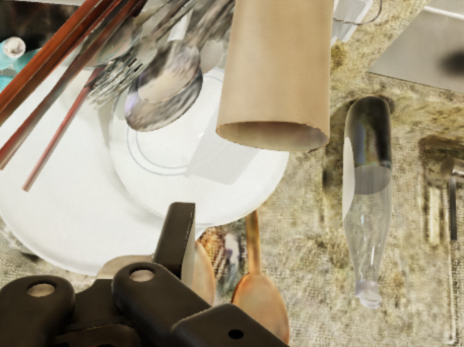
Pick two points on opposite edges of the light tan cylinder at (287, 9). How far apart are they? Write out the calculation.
True span ~ 5.1 cm
Opposite edges: (234, 5), (332, 13)
Span in the image = sqrt((332 - 234)**2 + (13 - 5)**2) = 98 px
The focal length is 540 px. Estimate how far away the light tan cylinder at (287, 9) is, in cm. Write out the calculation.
Depth = focal length * true span / span in the image = 540 * 5.1 / 98 = 28.1 cm
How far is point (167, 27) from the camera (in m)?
0.386
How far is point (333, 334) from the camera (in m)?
0.701
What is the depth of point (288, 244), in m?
0.740
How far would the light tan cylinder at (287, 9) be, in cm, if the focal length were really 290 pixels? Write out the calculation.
Depth = focal length * true span / span in the image = 290 * 5.1 / 98 = 15.1 cm
